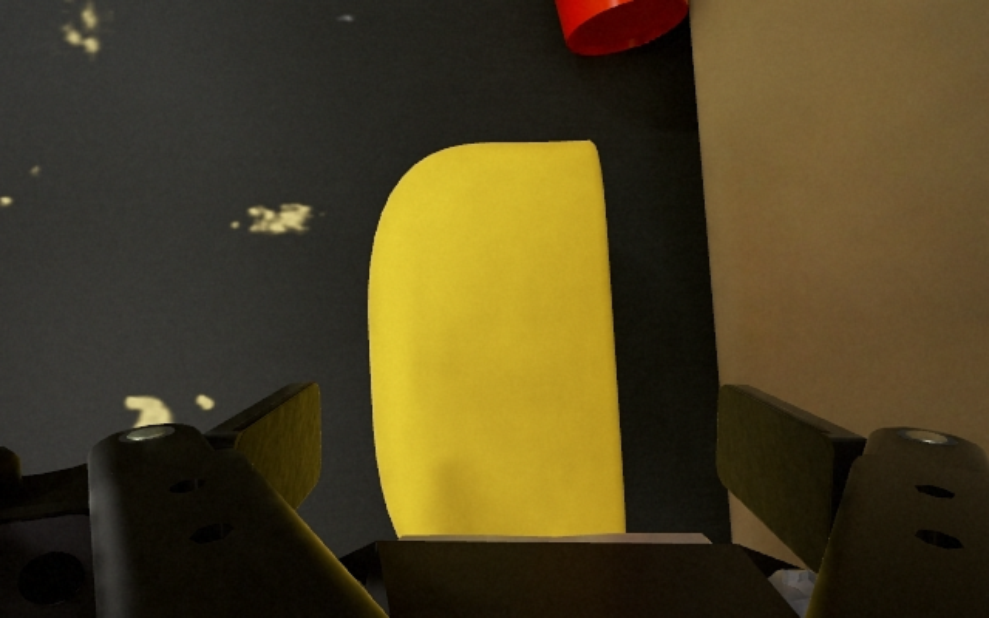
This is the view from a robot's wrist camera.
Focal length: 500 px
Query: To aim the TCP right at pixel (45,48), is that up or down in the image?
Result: up
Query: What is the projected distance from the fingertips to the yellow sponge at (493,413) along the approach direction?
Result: 1.1 inches
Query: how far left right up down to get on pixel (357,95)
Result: 2.7 inches to the left, 4.6 inches up
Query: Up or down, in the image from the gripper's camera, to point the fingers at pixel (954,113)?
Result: up
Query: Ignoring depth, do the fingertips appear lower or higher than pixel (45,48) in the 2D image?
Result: lower
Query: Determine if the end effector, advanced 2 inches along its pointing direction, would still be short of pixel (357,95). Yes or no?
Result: yes
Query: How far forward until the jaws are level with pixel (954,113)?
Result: 1.6 inches
